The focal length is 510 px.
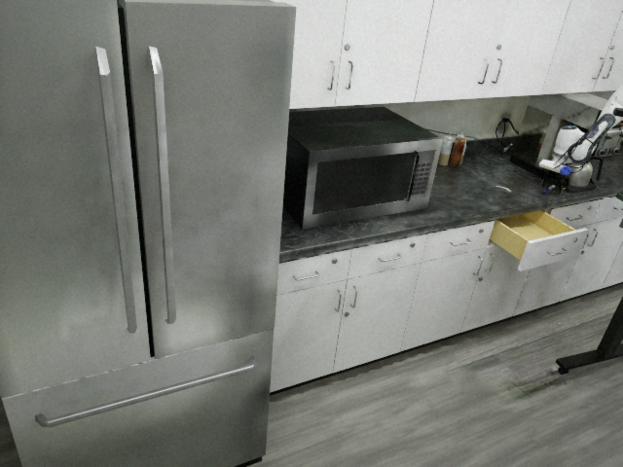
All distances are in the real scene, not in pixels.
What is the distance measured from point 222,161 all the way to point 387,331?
4.753ft

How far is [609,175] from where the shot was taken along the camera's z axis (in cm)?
295.7

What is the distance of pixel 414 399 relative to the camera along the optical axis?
2.501 m

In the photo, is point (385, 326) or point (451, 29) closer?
point (451, 29)

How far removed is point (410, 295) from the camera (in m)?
2.426

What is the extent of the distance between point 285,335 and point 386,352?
0.657 m

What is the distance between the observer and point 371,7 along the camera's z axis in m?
1.912

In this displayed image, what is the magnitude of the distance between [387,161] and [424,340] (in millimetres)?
1068

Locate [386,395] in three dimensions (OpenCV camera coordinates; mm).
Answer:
(372, 799, 2506)

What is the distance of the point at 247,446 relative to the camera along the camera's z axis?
6.613 feet

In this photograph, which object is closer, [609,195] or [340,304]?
[340,304]

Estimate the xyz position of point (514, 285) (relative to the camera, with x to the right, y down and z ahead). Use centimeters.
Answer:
(112.3, 28.8, 281.2)

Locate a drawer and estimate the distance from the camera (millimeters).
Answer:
(308, 277), 2021 millimeters

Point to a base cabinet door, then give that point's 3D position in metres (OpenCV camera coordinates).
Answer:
(447, 307), at (0.701, 0.384, 2.622)

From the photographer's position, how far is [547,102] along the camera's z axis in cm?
271.1

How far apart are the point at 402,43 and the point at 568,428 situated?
6.379ft

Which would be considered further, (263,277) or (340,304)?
(340,304)

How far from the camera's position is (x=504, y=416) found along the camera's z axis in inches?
96.76

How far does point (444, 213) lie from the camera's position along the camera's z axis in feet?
7.652
